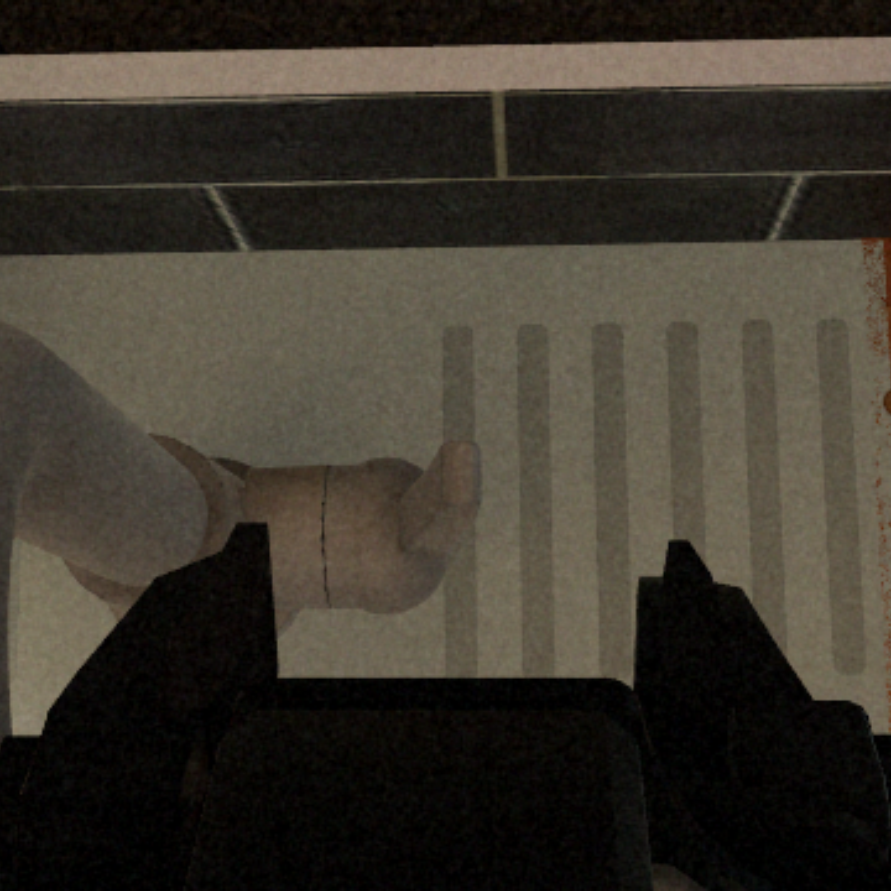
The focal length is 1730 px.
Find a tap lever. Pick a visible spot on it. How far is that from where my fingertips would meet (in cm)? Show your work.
Where the fingertips would meet: at (451, 614), depth ≈ 19.2 cm
Tap lever: at (387, 538), depth ≈ 35.3 cm
Ahead = object depth - fingertip depth = 35.3 - 19.2 = 16.1 cm
Right of the fingertips ≈ -1.9 cm
Down from the fingertips ≈ 0.0 cm
Distance = √(ahead² + right² + down²) = √(16.1² + (-1.9)² + 0.0²) = 16.2 cm
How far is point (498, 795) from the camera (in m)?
0.11
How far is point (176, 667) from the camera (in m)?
0.16
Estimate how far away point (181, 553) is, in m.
0.33
